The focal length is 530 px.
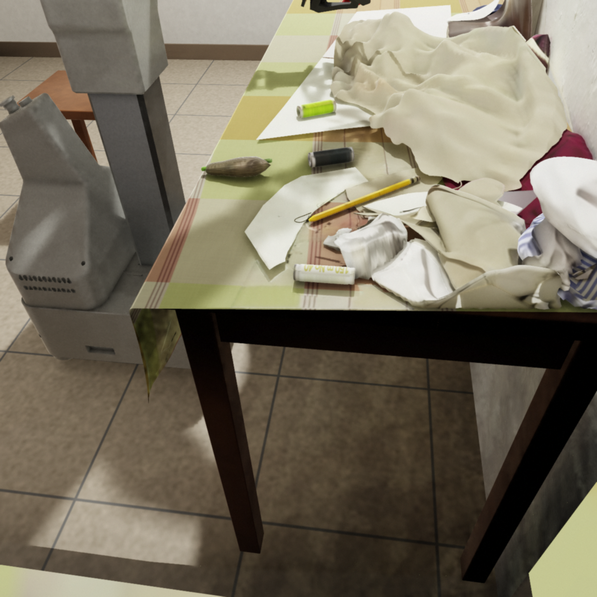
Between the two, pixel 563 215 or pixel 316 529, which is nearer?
pixel 563 215

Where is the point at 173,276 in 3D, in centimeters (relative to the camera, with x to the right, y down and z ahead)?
(-14.3, -2.5, 60.1)

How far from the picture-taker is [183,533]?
44.34 inches

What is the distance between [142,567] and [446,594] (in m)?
0.610

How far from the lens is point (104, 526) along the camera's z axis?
1143mm

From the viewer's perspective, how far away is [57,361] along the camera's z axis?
1.493 m

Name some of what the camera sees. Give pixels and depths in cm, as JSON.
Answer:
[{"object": "yellow pencil", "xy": [378, 193], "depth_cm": 70.1}, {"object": "black thread spool", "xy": [341, 154], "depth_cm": 76.1}, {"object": "large beige fabric", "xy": [450, 107], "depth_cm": 80.0}]

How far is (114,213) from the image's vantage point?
1.341 m

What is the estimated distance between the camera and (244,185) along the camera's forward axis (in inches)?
29.18

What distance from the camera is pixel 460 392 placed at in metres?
1.369

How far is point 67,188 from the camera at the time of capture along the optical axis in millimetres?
1271

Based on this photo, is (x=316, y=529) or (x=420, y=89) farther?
(x=316, y=529)

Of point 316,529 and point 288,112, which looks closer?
point 288,112

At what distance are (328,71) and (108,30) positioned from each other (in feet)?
1.371

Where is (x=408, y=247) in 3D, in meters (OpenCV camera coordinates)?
(0.124, -0.058, 0.594)

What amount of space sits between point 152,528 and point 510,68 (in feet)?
3.770

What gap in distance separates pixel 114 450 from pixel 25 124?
0.783 m

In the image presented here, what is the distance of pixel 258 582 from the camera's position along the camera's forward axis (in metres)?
1.050
